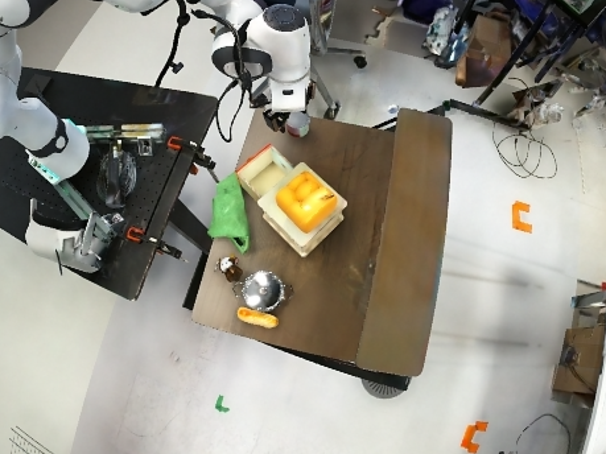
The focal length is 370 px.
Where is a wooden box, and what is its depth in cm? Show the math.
Position in the image: (277, 172)
Opposite edges: (251, 157), (328, 234)
Size in the image = sqrt((328 - 251)**2 + (234 - 157)**2) = 109 px
True size ~ 27.0 cm
Distance = focal length * true size / size in the image = 370 * 27.0 / 109 = 91.7 cm
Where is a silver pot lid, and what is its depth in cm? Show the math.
Position in the image: (264, 287)
Opposite edges: (242, 291), (284, 291)
Size in the image = 284 - 242 = 42 px
True size ~ 10.0 cm
Distance = focal length * true size / size in the image = 370 * 10.0 / 42 = 88.1 cm
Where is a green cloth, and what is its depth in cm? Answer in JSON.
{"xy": [227, 197], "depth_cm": 95.9}
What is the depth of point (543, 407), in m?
1.197
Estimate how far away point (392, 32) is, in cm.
204.2
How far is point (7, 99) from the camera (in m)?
0.595
